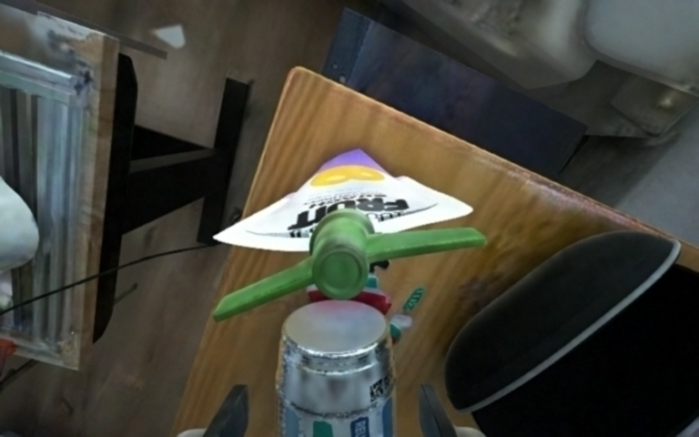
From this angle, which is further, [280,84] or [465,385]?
[280,84]

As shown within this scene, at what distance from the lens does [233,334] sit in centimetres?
22.7

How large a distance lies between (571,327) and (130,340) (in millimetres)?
1742

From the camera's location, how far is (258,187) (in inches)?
7.57

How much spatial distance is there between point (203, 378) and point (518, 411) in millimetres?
241

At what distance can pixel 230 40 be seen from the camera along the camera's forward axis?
0.998 meters

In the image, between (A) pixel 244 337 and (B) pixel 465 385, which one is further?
(A) pixel 244 337

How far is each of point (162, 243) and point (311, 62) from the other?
0.927 meters

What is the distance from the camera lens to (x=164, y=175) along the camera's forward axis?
2.219 feet

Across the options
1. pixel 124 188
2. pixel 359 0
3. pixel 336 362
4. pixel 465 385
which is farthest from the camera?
pixel 359 0

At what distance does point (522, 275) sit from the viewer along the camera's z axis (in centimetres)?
20.7

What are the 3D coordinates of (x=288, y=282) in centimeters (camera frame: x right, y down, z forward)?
(-1.4, 1.5, 6.8)

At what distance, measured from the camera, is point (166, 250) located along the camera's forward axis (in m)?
1.236

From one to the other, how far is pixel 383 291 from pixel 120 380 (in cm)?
183.3

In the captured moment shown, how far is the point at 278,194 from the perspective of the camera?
0.194 m

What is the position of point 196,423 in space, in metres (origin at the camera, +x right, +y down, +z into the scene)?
(-0.131, 0.175, 0.254)

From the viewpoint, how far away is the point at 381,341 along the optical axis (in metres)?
0.165

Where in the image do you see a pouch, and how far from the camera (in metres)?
(334, 213), 0.078 metres
